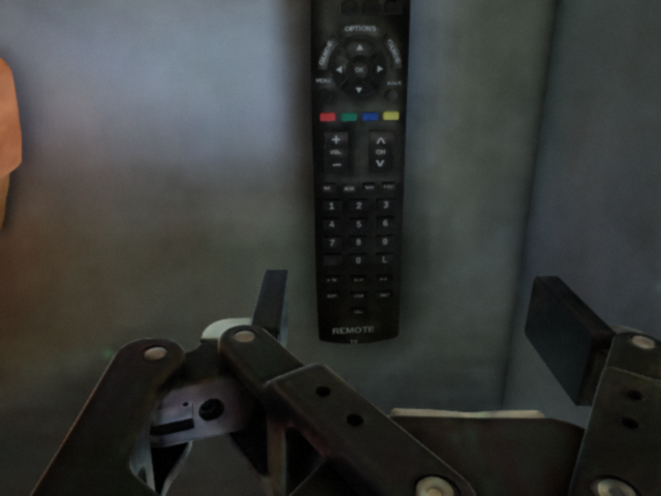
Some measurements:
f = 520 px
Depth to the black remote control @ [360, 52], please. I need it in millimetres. It's 256 millimetres away.
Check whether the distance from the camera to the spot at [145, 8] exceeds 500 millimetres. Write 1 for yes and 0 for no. 0
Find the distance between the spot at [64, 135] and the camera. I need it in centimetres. The spot at [64, 135] sits about 29.1 centimetres away.
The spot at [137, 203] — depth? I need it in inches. Its depth is about 12.1 inches.
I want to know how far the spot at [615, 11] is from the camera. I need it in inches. 8.8 inches or so.
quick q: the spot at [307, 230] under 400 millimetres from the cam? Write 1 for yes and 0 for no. 1
